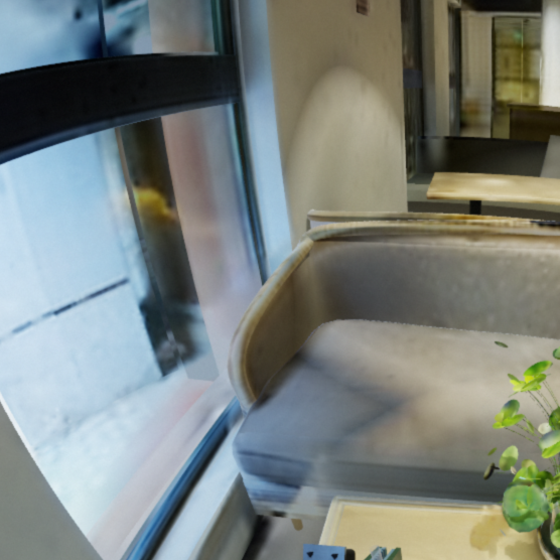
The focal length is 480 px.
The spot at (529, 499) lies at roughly 372 mm from the camera.
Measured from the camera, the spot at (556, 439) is 430 mm away.
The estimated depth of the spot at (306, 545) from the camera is 244 mm.
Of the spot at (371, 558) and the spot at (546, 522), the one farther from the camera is the spot at (546, 522).
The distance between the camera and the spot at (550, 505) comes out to 416 mm.
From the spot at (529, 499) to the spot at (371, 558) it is 188 mm.
